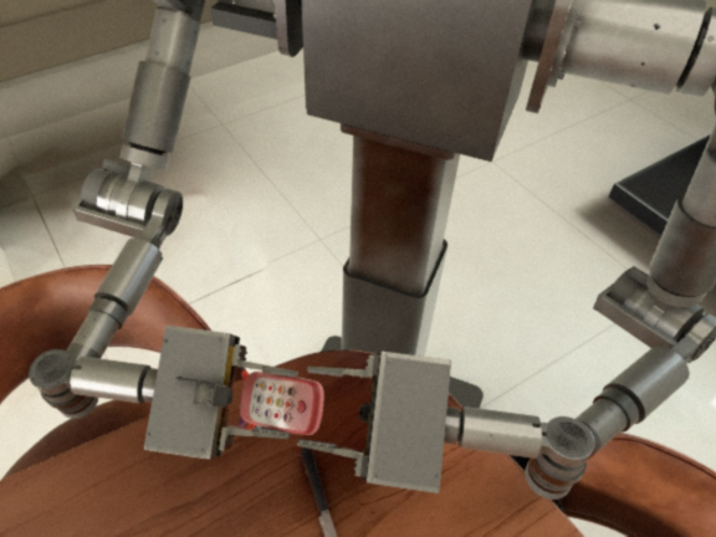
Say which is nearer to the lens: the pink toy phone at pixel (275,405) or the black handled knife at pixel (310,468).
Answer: the pink toy phone
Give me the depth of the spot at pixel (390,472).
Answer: about 70.5 centimeters
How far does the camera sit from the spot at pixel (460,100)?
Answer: about 77.2 centimeters
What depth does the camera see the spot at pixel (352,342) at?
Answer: about 126.4 centimeters
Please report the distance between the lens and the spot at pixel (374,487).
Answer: about 86.6 centimeters
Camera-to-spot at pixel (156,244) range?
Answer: about 93.8 centimeters
